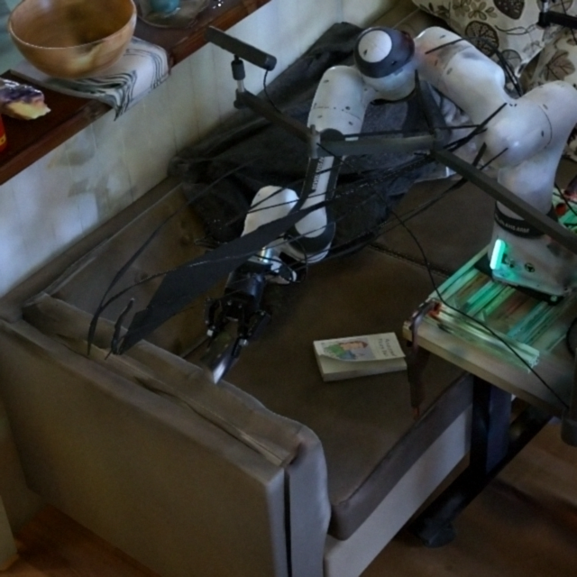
- measured distance the book at 362,350 to the purple yellow chunk at 19,102: 1.0 m.
- point 469,435 → point 321,292 length: 0.5 m.
- range point 545,459 to point 299,31: 1.3 m.
- the book at 362,350 camera range: 3.1 m.
- true distance point 92,138 to point 60,234: 0.2 m.
